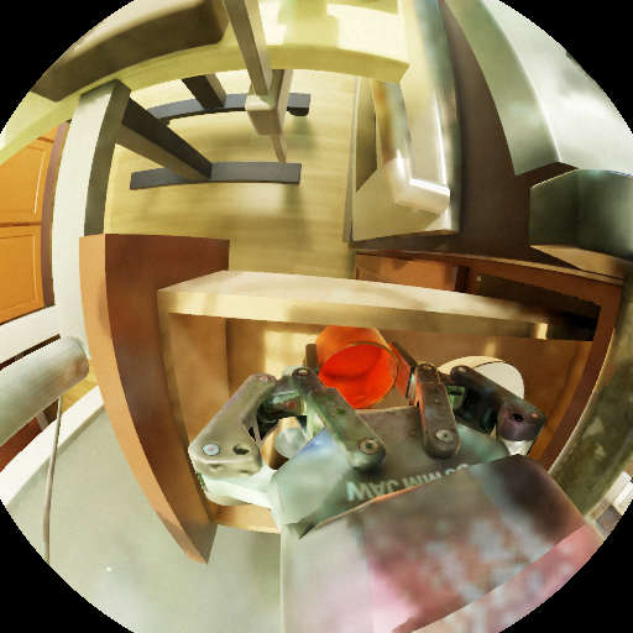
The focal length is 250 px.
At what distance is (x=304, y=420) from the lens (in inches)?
4.51

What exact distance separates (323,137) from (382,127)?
79.0cm

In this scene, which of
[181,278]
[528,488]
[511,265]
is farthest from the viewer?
[511,265]

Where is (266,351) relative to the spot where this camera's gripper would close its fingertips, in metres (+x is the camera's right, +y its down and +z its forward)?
(-0.066, 0.004, 0.039)

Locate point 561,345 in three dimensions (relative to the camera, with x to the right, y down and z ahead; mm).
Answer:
(328, 39, 221)

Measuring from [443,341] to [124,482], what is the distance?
1.408ft

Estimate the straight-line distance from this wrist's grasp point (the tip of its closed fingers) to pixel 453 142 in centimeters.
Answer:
21.7

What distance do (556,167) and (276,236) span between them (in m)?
0.868

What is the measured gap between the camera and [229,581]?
13.8 cm

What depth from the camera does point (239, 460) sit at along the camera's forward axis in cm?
6.4

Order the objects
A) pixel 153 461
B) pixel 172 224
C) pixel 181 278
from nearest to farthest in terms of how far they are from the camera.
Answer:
pixel 153 461
pixel 181 278
pixel 172 224

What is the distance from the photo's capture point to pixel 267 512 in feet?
0.551

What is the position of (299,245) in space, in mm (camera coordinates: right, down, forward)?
(-60, -257, 885)

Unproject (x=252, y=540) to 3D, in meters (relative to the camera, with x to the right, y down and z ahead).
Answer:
(-0.071, 0.250, 0.195)

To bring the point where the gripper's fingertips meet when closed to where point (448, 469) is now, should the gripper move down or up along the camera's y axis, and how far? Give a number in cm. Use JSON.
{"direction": "down", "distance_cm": 2.0}

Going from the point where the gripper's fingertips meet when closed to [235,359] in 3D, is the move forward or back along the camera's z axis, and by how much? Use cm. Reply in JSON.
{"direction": "forward", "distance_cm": 4.0}

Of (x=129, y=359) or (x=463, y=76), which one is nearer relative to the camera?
(x=129, y=359)

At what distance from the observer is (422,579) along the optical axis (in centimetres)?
1.9

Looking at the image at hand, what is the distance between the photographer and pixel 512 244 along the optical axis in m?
0.132

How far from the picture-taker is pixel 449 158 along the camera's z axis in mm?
178

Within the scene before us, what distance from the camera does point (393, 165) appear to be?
175 millimetres

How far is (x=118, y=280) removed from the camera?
0.236ft

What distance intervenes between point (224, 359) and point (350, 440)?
159 mm

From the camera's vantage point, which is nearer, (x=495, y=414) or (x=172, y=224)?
(x=495, y=414)

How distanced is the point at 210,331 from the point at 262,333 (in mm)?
48

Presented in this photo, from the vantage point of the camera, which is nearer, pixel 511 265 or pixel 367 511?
pixel 367 511

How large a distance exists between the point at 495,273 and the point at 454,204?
0.073 m
